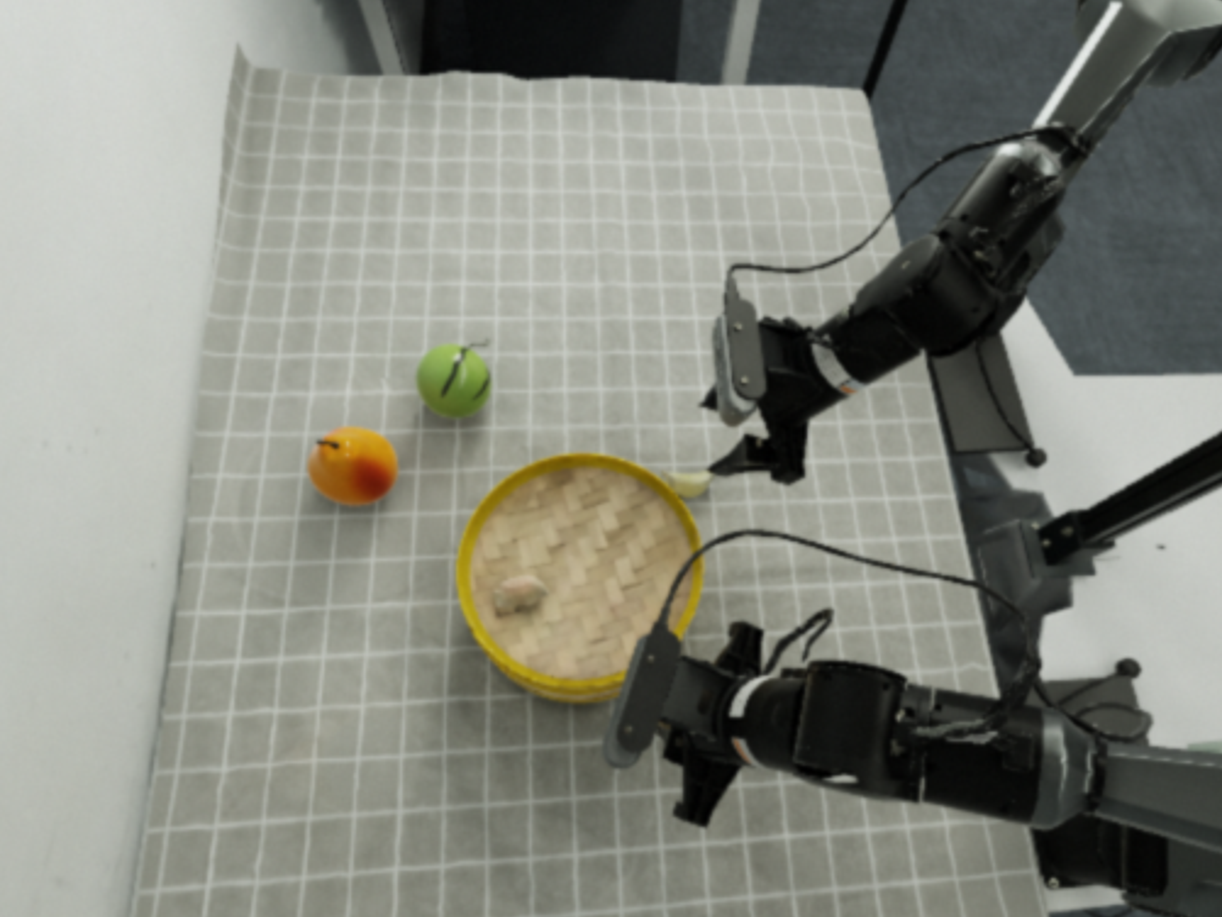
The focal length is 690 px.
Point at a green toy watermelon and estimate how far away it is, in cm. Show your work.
Position in the image: (459, 391)
Edge pixels: (415, 382), (490, 378)
Apparent size = √((490 - 415)² + (382 - 378)²) = 75 px
Actual size ≈ 7.3 cm
Distance from the camera = focal length × actual size / apparent size = 690 × 7.3 / 75 = 67.2 cm
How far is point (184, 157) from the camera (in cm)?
71.8
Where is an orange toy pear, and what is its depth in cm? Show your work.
Position in the image: (340, 457)
Edge pixels: (352, 427), (352, 504)
Apparent size = 504 - 427 = 77 px
Actual size ≈ 7.4 cm
Distance from the camera = focal length × actual size / apparent size = 690 × 7.4 / 77 = 66.3 cm
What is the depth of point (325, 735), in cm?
62.7
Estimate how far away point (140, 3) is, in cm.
65.9
